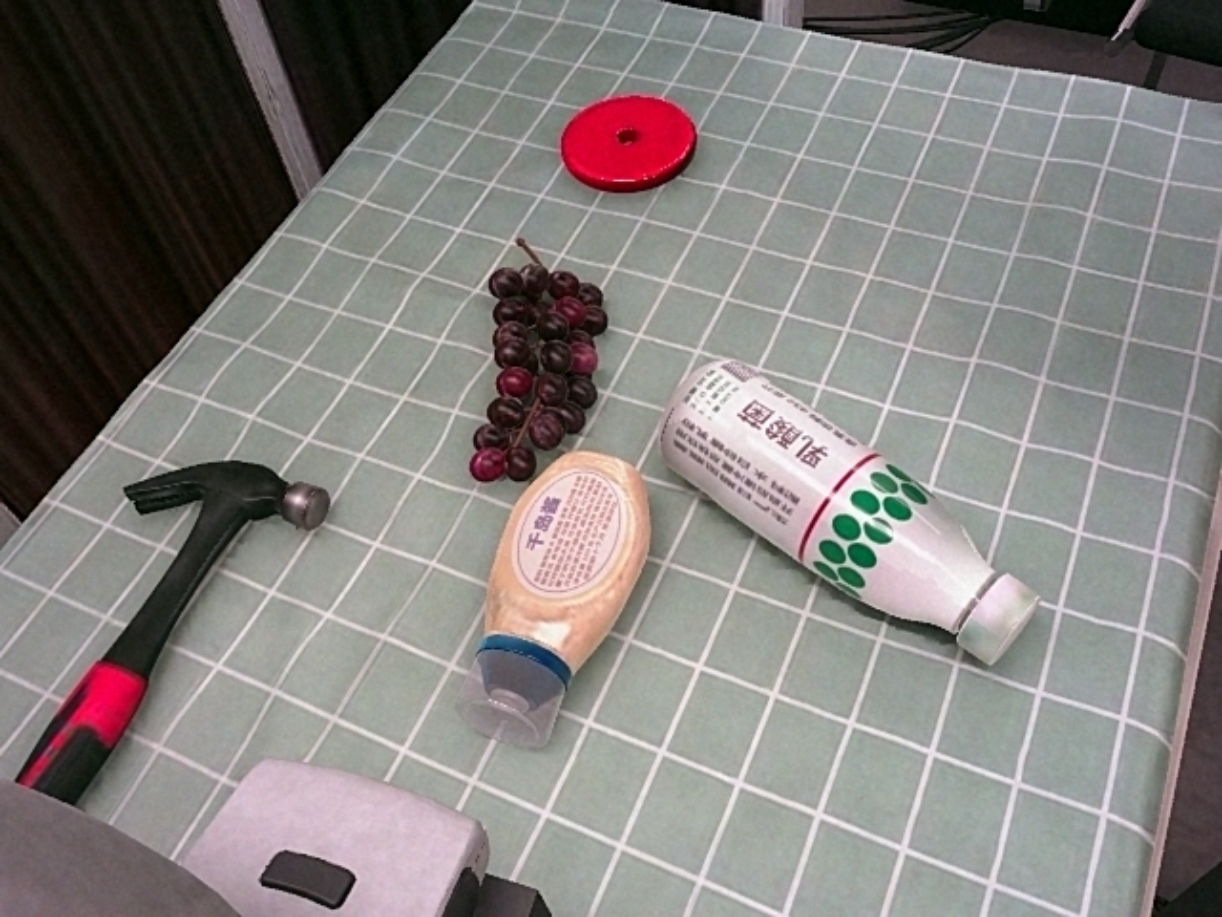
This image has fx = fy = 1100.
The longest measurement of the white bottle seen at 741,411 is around 180 mm.
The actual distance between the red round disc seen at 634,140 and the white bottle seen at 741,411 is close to 311 mm.
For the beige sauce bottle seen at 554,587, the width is 71 mm.
